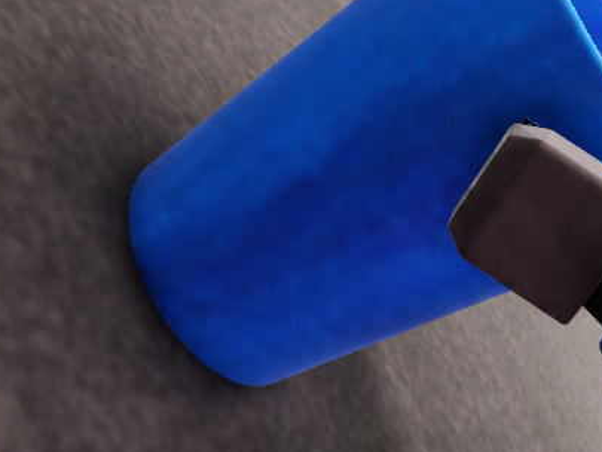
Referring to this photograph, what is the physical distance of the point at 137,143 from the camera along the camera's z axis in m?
0.19

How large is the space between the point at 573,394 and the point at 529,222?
22.3cm

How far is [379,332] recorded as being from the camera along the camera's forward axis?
168 millimetres

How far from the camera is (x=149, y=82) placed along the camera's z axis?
204 millimetres

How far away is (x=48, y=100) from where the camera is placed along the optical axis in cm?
17.5

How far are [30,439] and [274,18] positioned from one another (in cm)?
16.0

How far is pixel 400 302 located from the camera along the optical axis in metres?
0.16

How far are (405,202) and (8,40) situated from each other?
0.07 m

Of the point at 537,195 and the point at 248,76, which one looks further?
the point at 248,76

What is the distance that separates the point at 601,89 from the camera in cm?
13.0

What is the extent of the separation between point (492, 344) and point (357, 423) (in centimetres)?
9.4

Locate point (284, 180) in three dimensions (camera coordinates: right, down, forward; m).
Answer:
(-0.002, -0.007, 0.155)

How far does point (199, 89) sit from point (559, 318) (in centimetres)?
11.6

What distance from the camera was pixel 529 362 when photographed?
1.019 ft

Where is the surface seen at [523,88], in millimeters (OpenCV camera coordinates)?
(29, -18, 134)

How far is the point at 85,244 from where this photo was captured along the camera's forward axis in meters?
0.17

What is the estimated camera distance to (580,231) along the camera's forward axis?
121 millimetres

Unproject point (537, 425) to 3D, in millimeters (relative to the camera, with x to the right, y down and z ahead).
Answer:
(66, 56, 290)

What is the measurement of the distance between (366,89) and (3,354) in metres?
0.06
